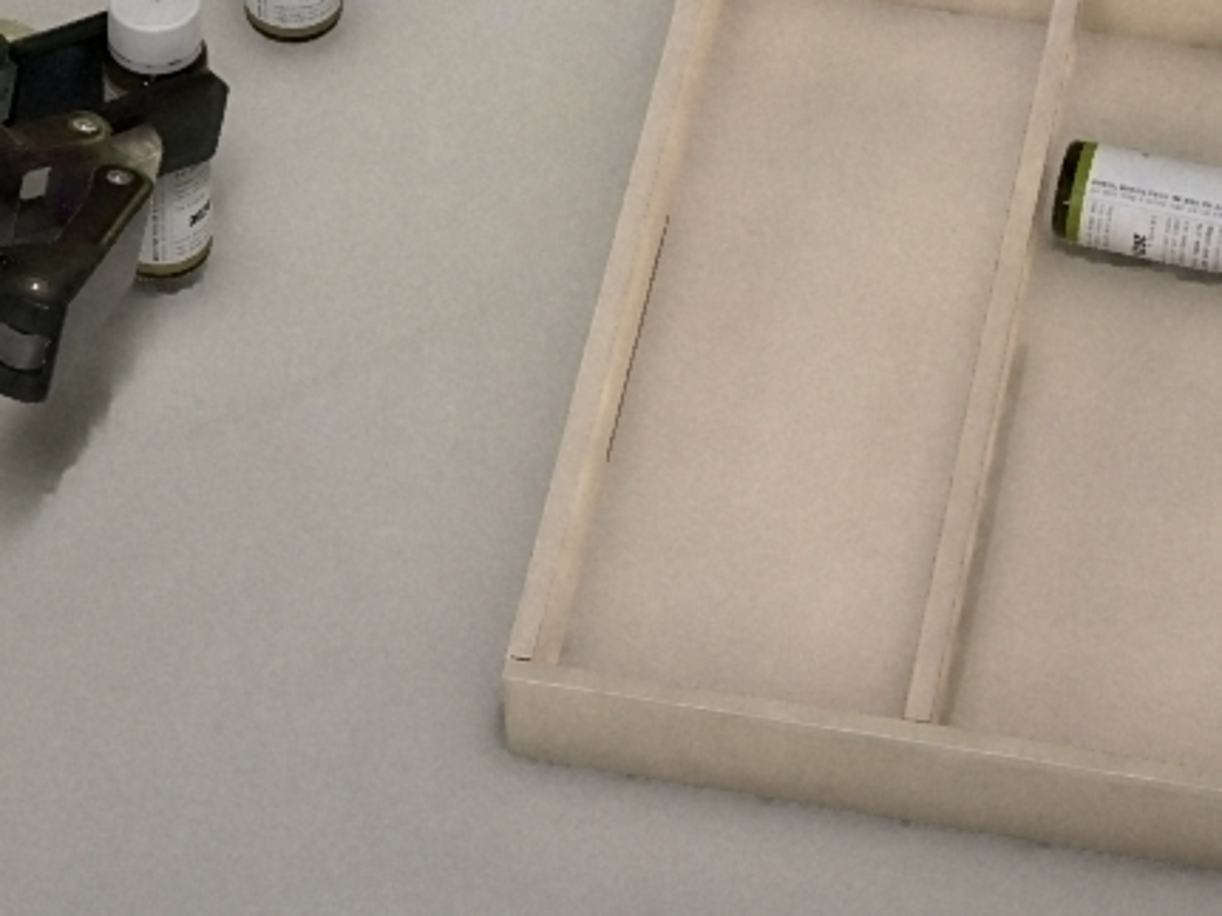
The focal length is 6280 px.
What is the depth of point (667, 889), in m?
1.333
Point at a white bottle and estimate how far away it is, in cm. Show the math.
Location: (1138, 219)
Edge pixels: (1133, 254), (1153, 153)
Size in the image = sqrt((1153 - 1133)^2 + (254 - 153)^2) = 103 px
Actual size ≈ 2.4 cm
Distance = focal length * actual size / size in the image = 6280 * 2.4 / 103 = 146.3 cm
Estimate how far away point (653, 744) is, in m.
1.345
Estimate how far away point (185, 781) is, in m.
1.356
